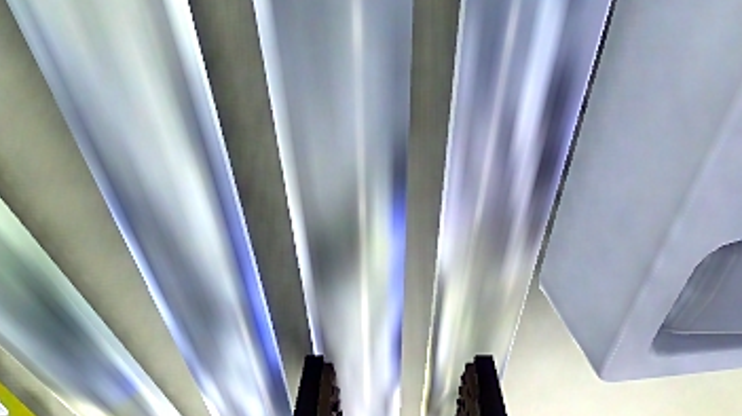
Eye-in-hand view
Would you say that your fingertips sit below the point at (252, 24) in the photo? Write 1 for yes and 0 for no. 1
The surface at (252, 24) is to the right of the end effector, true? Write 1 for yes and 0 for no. 0
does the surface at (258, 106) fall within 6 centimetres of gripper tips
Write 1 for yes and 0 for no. 0
